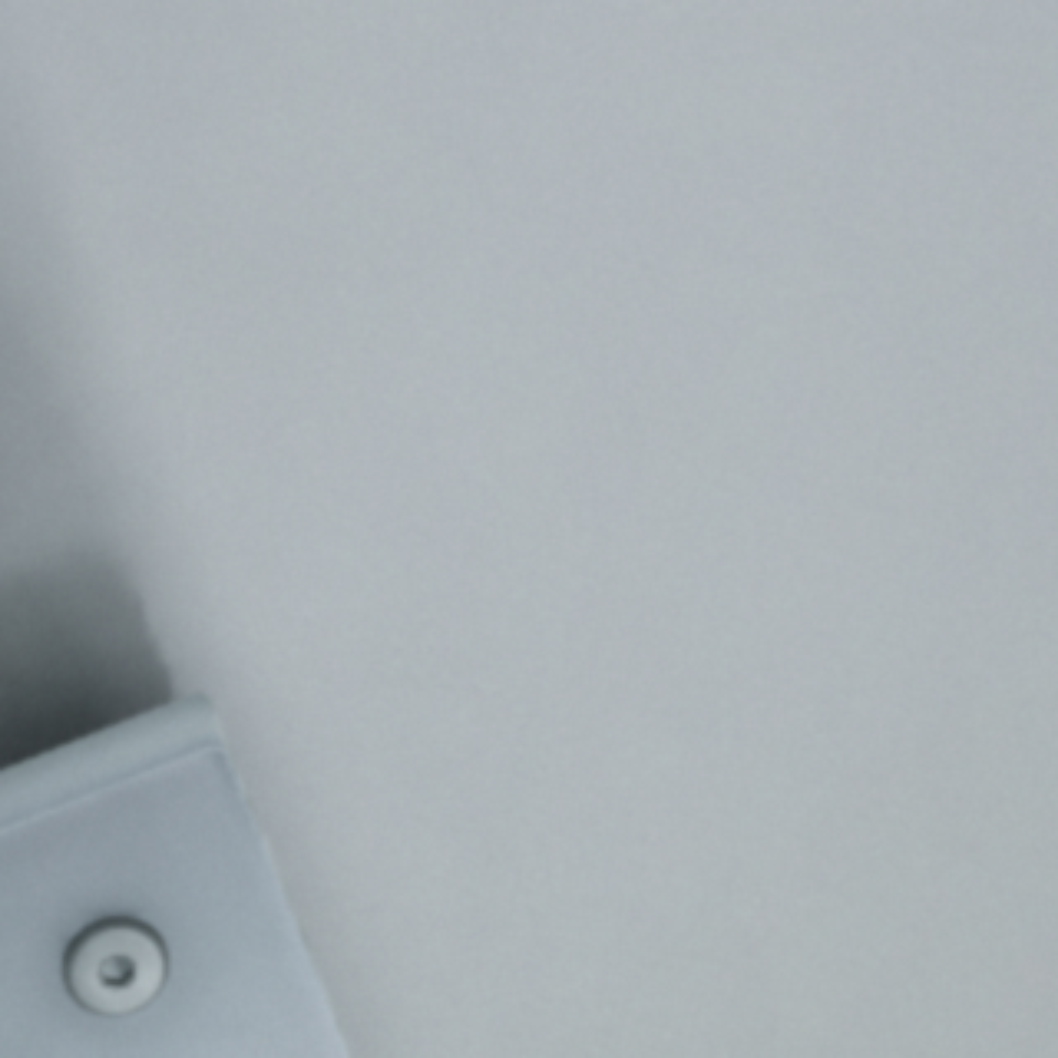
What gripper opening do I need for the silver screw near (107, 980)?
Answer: 1.0 cm.
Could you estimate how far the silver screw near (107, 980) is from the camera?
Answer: 18.2 cm.
